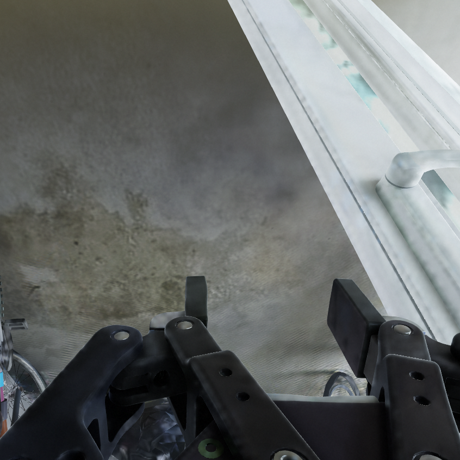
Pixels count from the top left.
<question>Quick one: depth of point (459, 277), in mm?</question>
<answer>240 mm</answer>
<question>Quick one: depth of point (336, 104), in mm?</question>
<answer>379 mm</answer>
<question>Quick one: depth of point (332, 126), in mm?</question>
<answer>357 mm</answer>
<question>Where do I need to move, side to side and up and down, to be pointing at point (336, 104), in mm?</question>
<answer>right by 101 mm / up by 71 mm</answer>
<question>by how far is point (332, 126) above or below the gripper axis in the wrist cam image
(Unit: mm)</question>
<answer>up by 53 mm</answer>
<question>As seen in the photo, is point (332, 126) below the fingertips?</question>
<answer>no</answer>
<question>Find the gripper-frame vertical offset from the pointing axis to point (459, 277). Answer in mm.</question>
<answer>down by 21 mm</answer>
